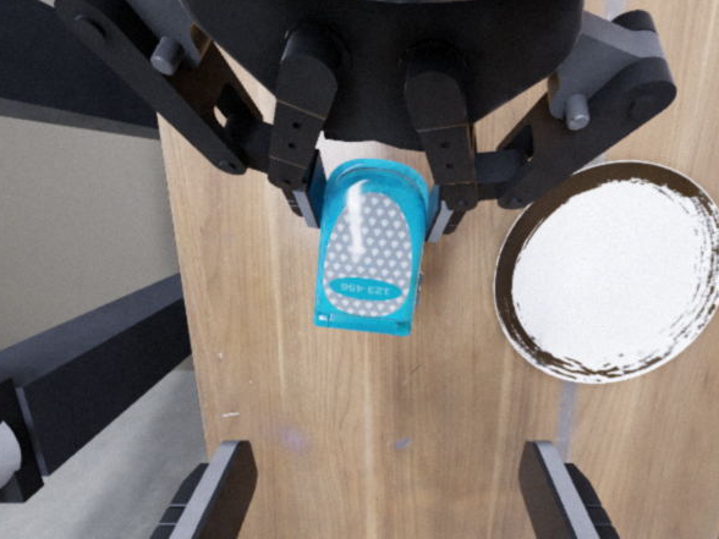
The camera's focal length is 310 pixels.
(1) If the jaws kept going straight ahead, would they pass within 5 centimetres of the teal rounded box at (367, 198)?
Solution: no
(2) How far forward along the tool axis does the teal rounded box sit relative to the gripper's fingertips? Report lengths in centimeters. Just the number.
Solution: 7
(3) Relative to the claw's center line in the wrist camera, how far up or down is the spot at (482, 65)? Report lengths in centimeters. Just the number. Use signs: + is down.
Solution: -11
(4) Does the white plate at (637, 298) appear on the left or right relative to the tool tip?
Solution: right
